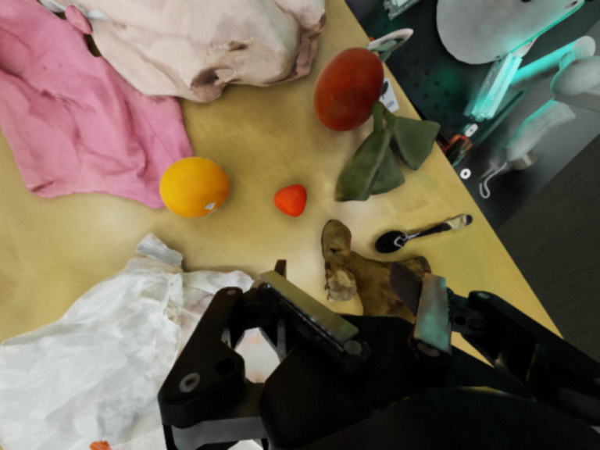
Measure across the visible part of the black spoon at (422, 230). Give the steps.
Physical size ≈ 14.8 cm
Endpoints: (375, 247), (468, 214)
Size in the image = √((468 − 375)² + (247 − 214)²) = 99 px
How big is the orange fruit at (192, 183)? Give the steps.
Physical size ≈ 6.6 cm
Endpoints: (180, 159), (207, 213)
Size in the image = √((207 − 180)² + (213 − 159)²) = 60 px
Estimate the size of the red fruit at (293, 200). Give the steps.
Physical size ≈ 4.2 cm
Endpoints: (273, 200), (306, 200)
Size in the image = 306 − 273 = 33 px
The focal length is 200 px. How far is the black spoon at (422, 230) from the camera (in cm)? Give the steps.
Depth = focal length × physical size / size in the image = 200 × 14.8 / 99 = 29.9 cm
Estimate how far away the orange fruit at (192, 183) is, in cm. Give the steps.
Depth = focal length × physical size / size in the image = 200 × 6.6 / 60 = 22.0 cm
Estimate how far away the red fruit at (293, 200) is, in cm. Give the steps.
Depth = focal length × physical size / size in the image = 200 × 4.2 / 33 = 25.5 cm
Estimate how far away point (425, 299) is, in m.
0.086
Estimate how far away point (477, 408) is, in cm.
3.2
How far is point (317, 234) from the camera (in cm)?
29.8
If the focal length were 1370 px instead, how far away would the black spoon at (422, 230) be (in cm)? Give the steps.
Depth = focal length × physical size / size in the image = 1370 × 14.8 / 99 = 204.8 cm
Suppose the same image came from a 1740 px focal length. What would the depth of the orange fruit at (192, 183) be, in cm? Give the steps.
Depth = focal length × physical size / size in the image = 1740 × 6.6 / 60 = 191.4 cm
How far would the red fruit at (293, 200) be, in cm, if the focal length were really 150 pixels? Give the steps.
Depth = focal length × physical size / size in the image = 150 × 4.2 / 33 = 19.1 cm
